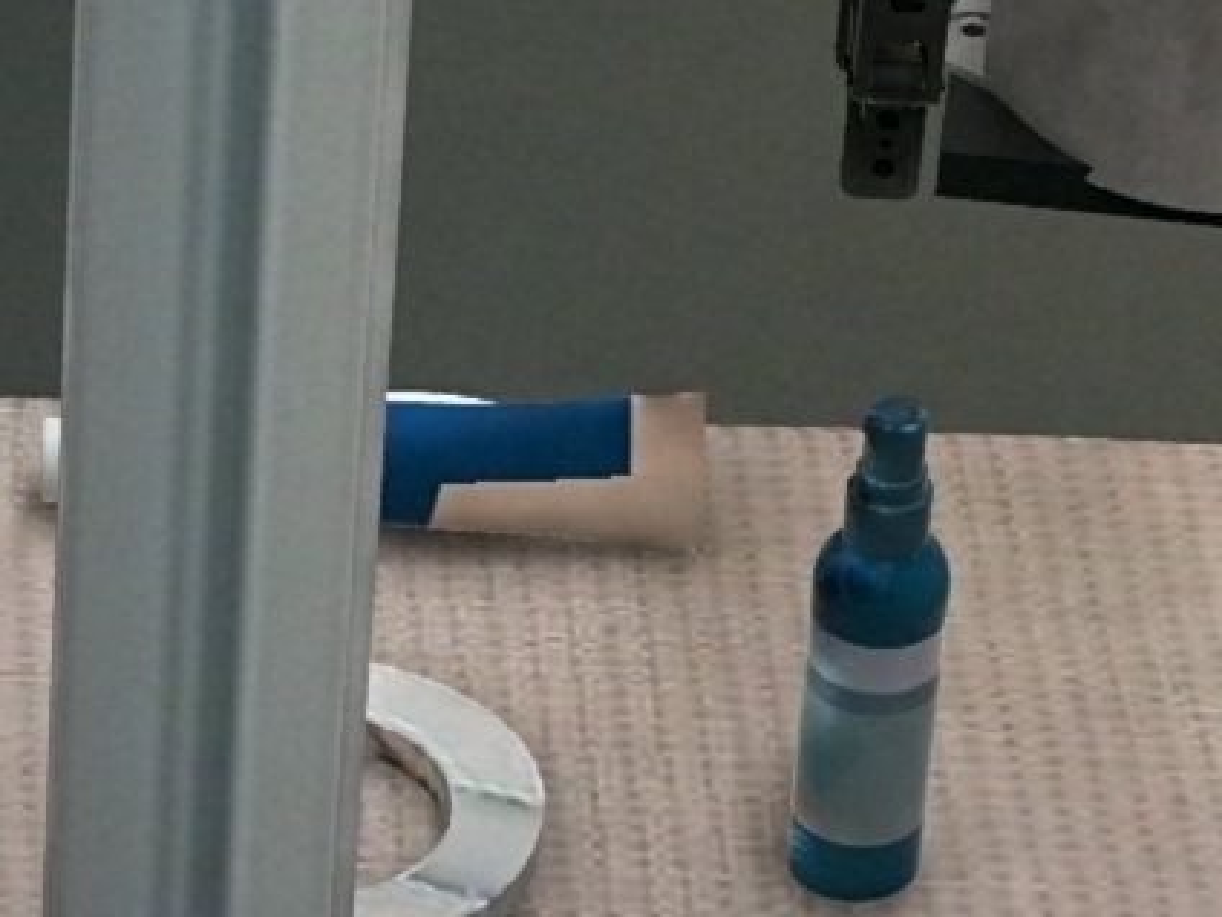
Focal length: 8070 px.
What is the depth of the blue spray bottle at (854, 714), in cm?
226.4
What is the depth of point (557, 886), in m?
2.270
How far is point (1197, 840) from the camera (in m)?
2.314
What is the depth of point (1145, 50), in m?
2.553
